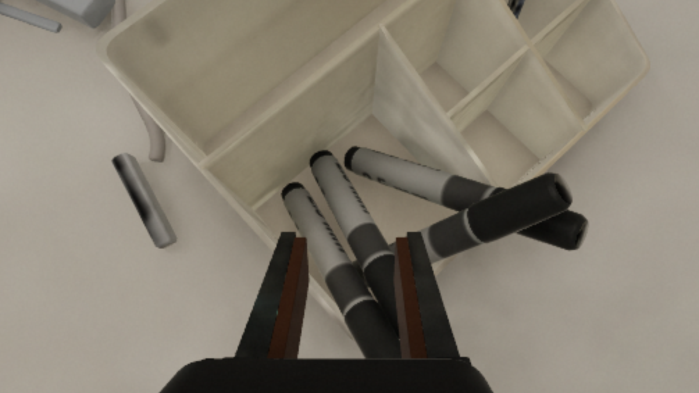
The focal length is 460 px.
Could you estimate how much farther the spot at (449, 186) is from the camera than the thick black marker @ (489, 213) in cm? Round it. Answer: 4
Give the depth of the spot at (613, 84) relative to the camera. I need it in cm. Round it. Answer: 28
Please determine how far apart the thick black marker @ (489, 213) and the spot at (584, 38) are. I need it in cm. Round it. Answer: 15
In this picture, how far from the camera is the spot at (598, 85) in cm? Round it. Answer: 29
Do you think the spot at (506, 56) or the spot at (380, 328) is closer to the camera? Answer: spot at (380, 328)
